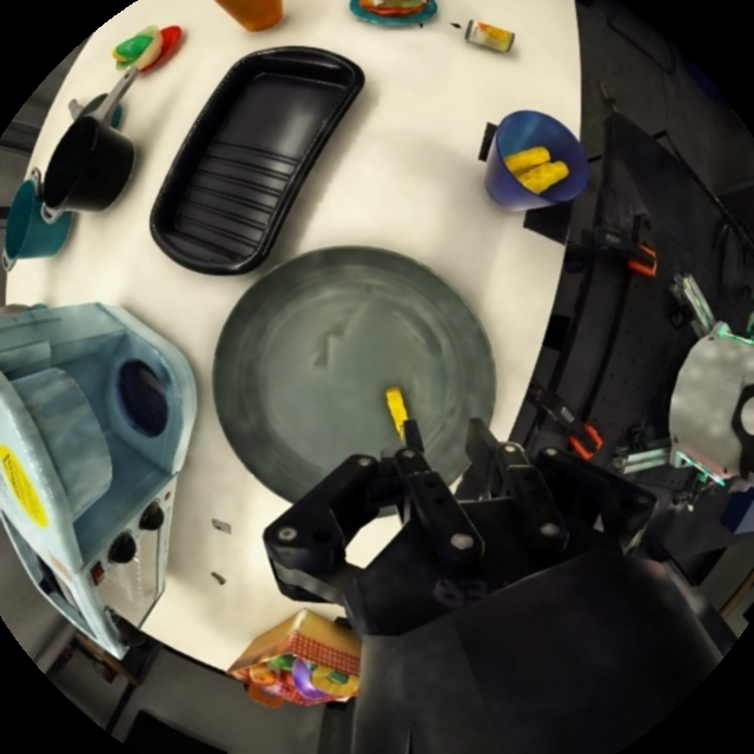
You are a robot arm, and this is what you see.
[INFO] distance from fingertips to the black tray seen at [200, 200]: 30.9 cm
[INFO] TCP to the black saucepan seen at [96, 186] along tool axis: 7.0 cm
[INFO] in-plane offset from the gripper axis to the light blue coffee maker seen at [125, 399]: Left: 30.9 cm; down: 1.3 cm
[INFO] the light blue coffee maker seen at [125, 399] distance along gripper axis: 7.8 cm
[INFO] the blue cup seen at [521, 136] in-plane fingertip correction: Right: 8.2 cm; up: 22.3 cm
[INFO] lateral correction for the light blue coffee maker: Left
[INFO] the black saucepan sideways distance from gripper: Left: 34.4 cm
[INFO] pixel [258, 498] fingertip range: 25.9 cm
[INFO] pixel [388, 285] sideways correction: Left: 2.9 cm
